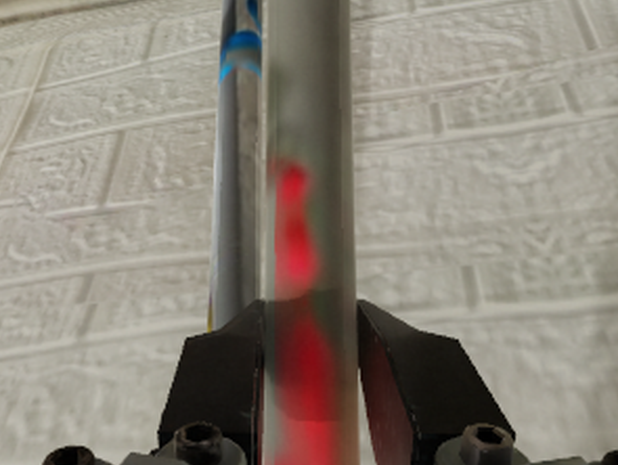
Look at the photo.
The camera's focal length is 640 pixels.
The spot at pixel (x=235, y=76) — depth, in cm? 33.1 cm
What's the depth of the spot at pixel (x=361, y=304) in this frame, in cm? 12.5 cm
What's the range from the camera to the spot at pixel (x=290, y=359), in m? 0.118 m
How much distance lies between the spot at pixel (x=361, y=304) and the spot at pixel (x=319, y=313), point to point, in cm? 0.9 cm
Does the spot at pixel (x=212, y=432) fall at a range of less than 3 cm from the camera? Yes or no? no
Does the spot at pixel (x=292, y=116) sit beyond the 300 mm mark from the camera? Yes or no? no
